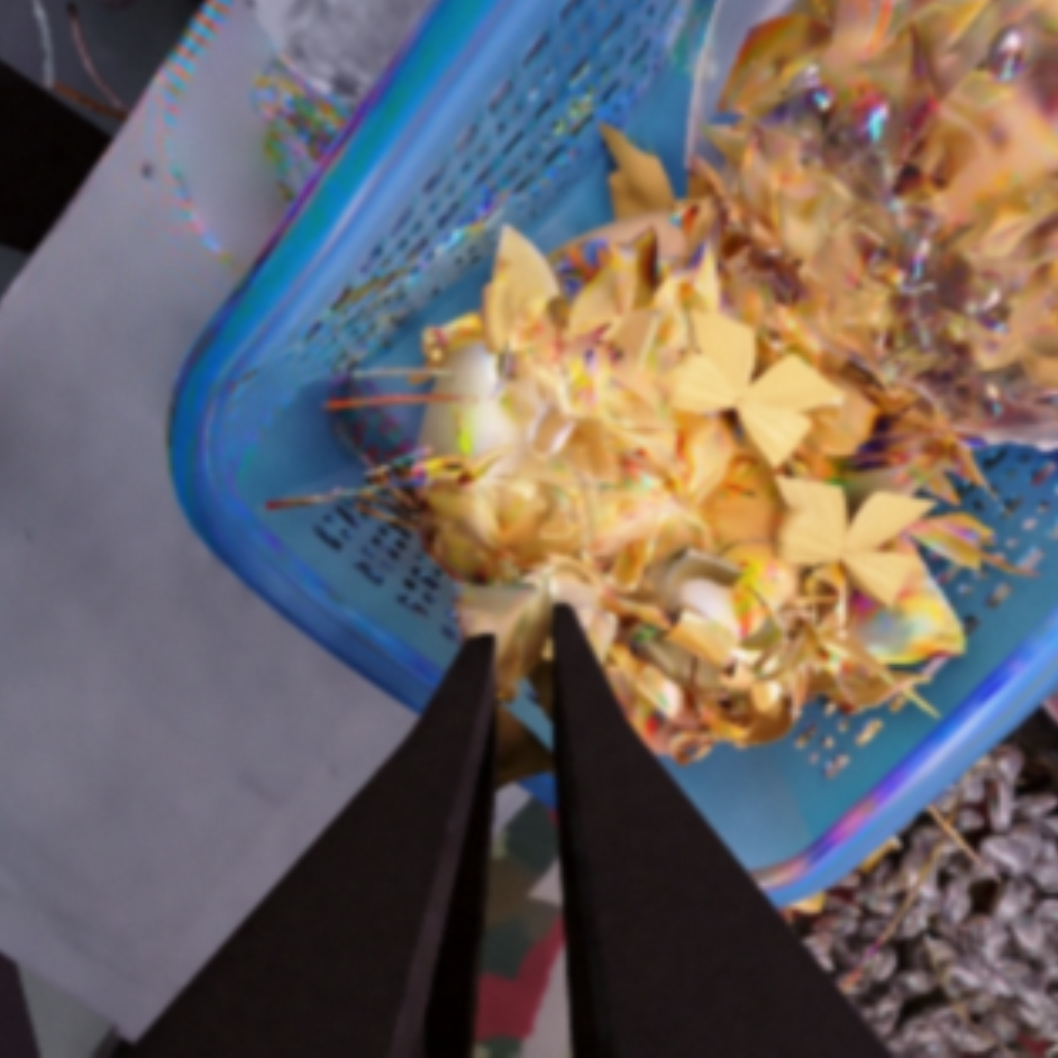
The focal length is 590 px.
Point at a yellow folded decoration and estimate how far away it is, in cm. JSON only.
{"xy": [517, 304], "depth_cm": 14.4}
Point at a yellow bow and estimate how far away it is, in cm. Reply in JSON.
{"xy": [773, 399], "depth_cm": 15.0}
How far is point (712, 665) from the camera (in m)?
0.15
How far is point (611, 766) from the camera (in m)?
0.06
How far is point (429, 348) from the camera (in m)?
0.16
